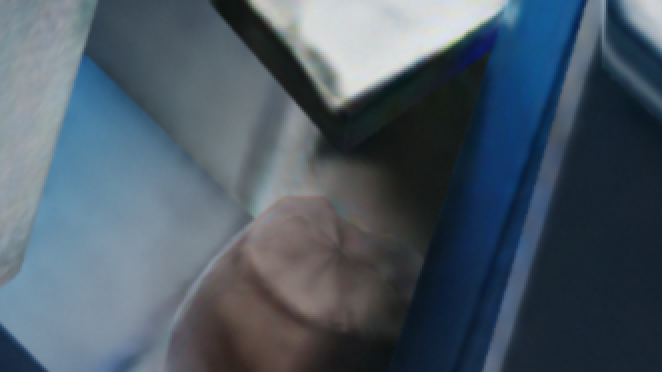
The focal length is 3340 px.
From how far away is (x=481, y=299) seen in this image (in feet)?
2.786

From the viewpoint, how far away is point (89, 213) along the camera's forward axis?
1.081m

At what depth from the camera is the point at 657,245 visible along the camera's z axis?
0.676 m

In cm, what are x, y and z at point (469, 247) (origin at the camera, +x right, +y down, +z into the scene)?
(3.5, 1.5, 84.2)

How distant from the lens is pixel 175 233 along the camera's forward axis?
3.551 feet

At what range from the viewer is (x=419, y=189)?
102.2cm

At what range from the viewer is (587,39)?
26.92 inches

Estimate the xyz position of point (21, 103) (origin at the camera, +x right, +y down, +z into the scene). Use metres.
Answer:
(-0.072, -0.019, 0.780)

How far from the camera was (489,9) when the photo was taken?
2.656 feet

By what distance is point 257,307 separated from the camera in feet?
3.169

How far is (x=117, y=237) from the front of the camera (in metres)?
1.075

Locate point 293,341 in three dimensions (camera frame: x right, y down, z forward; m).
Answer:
(-0.011, 0.045, 0.962)
